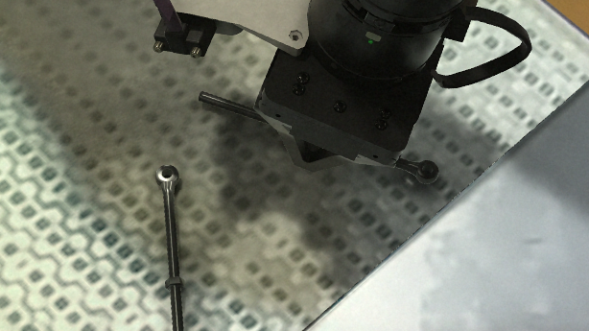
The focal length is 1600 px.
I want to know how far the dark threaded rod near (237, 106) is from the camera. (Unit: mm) 794 mm
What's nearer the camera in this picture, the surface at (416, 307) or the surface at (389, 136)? the surface at (416, 307)
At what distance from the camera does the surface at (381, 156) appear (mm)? 682 mm
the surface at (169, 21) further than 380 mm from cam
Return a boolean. true
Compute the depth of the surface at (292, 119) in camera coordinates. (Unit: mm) 681 mm
